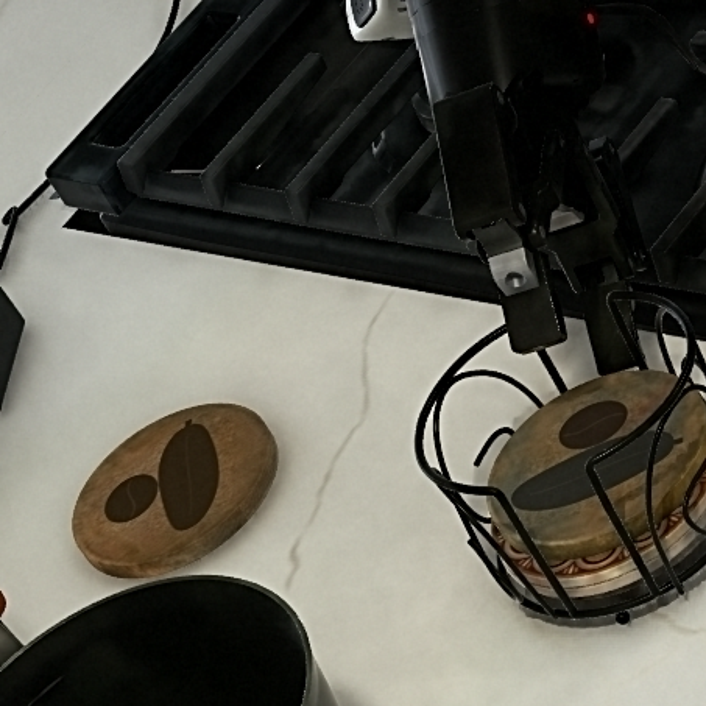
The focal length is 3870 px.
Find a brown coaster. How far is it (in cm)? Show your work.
Position in the image: (123, 532)
Endpoints: (82, 552), (268, 428)
Size in the image = √((268 − 82)² + (552 − 428)²) = 224 px
True size ≈ 10.0 cm
Depth = focal length × true size / size in the image = 3870 × 10.0 / 224 = 172.8 cm
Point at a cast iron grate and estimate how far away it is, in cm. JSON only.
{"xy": [332, 169], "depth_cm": 183.0}
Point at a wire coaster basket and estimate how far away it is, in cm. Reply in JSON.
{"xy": [455, 490], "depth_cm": 152.0}
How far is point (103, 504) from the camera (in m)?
1.749
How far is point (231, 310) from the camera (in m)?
1.833
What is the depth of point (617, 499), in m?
1.542
